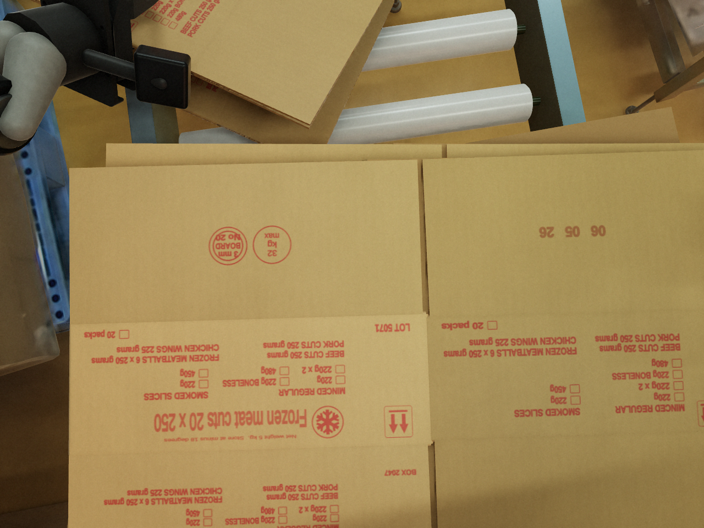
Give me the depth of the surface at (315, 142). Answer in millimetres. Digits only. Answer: 545
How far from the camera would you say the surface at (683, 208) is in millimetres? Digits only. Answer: 373
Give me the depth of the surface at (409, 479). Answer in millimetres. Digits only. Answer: 358
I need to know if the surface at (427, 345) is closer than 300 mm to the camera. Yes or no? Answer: No.
